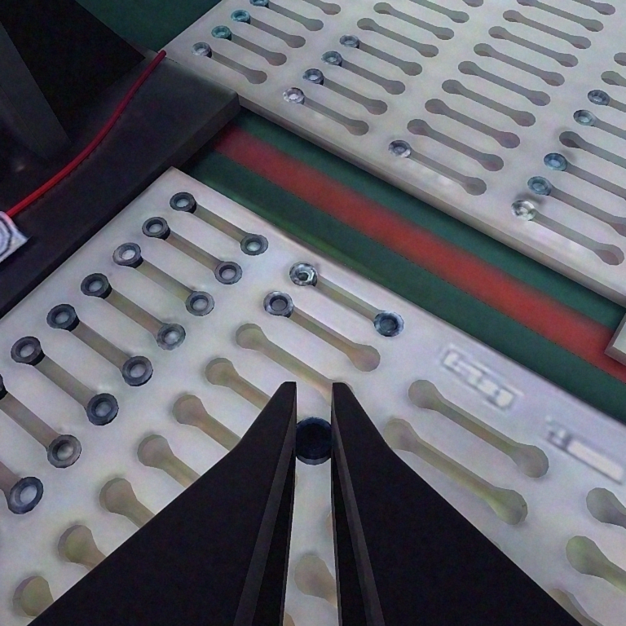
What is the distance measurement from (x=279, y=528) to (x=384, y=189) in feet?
0.525

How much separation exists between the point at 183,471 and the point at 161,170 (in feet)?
0.406

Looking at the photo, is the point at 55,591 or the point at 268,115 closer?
the point at 55,591

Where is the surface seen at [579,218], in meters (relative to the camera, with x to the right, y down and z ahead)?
(0.108, -0.038, 0.200)

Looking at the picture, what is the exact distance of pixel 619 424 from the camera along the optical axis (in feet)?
0.506

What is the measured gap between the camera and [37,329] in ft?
0.561

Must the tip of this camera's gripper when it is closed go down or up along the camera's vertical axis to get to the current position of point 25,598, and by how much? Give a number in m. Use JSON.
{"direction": "down", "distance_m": 0.058}

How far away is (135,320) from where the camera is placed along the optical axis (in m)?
0.177

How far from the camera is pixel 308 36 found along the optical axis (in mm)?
254

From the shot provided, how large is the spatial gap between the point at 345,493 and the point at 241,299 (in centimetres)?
10.8

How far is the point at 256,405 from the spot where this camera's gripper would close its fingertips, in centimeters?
5.1

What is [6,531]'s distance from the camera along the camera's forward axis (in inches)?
5.55

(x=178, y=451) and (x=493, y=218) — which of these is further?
(x=493, y=218)

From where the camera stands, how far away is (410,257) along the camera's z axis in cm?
20.1

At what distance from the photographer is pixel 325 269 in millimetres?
182

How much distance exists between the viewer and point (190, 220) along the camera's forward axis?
7.61 inches

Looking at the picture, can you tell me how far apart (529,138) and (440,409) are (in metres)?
0.135

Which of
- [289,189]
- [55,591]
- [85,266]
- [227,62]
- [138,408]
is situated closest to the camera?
[55,591]

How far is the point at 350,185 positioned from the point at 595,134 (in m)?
0.111

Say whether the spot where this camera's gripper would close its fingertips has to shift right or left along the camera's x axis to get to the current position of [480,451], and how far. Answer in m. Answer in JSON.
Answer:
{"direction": "right", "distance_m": 0.051}

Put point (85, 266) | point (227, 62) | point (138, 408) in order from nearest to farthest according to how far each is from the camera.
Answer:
point (138, 408) < point (85, 266) < point (227, 62)

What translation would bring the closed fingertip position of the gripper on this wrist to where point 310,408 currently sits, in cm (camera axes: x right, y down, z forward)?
(-0.1, 1.0, 4.2)

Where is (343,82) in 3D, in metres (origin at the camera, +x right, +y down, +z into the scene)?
(0.015, -0.111, 0.238)

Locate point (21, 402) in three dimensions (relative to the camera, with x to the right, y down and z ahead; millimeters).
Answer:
(-93, 29, 159)

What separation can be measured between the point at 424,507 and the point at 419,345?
0.355 feet

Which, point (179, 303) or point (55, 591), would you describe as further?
point (179, 303)

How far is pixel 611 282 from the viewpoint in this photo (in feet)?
0.614
